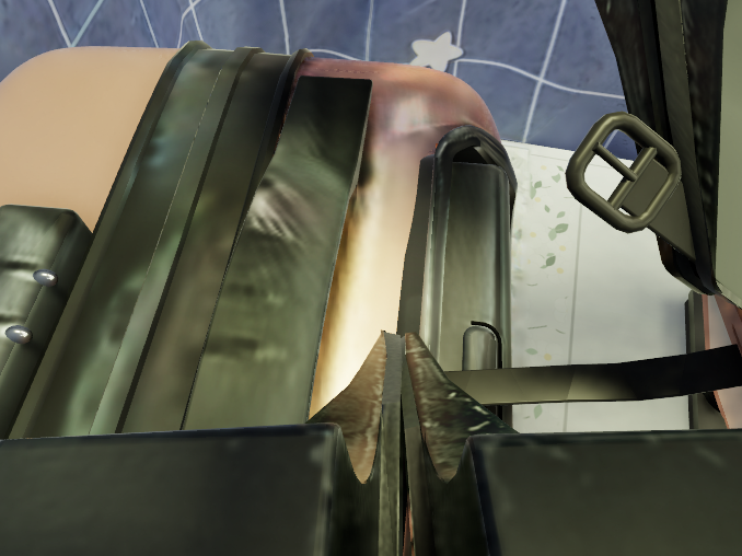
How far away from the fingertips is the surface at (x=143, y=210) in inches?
3.7in.
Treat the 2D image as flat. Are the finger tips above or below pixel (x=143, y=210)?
Below.
